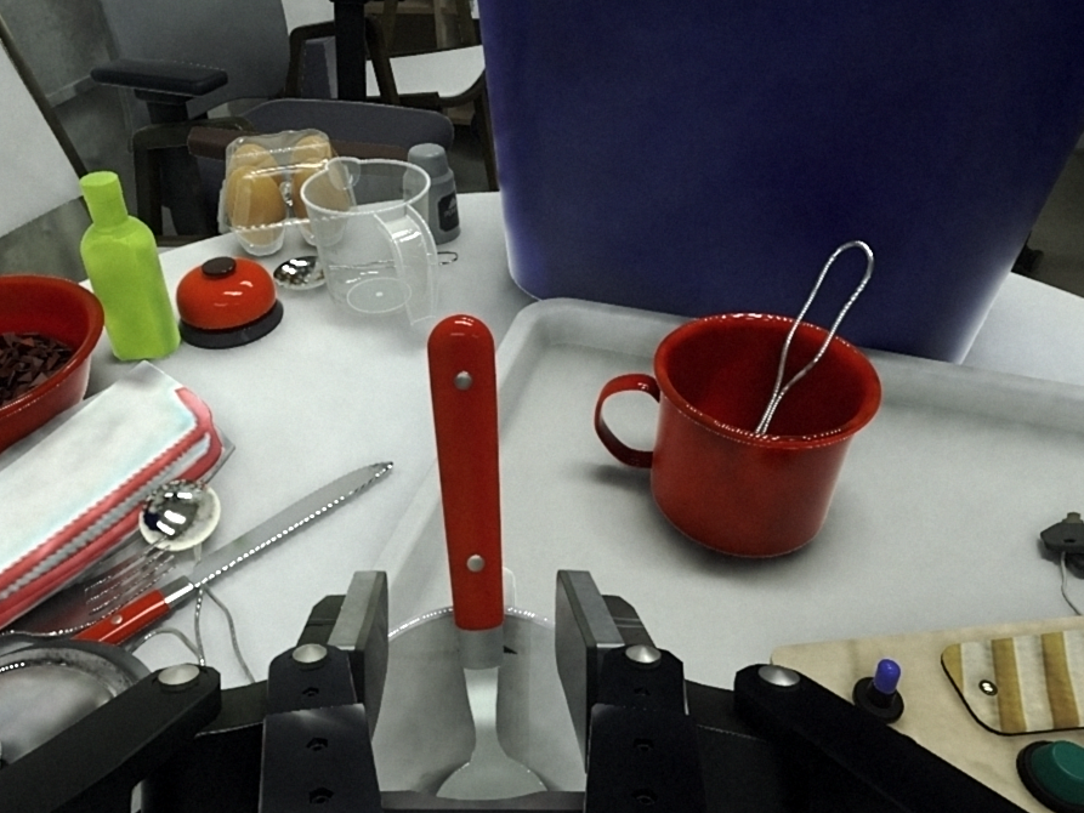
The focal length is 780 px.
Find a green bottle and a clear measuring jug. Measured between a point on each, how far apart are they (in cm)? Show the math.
Green bottle: at (115, 274), depth ≈ 47.0 cm
Clear measuring jug: at (362, 232), depth ≈ 48.3 cm
Gap in the image plane ≈ 14.9 cm
Depth gap = 48.3 − 47.0 = 1.3 cm
Straight-line distance = √(gap in the image plane² + depth gap²) = √(14.9² + 1.3²) = 15.0 cm
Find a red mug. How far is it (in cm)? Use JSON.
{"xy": [701, 427], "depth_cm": 31.9}
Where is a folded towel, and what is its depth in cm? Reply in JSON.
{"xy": [86, 455], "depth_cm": 38.8}
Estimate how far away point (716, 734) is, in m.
0.11
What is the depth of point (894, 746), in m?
0.10
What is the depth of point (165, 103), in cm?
127.6
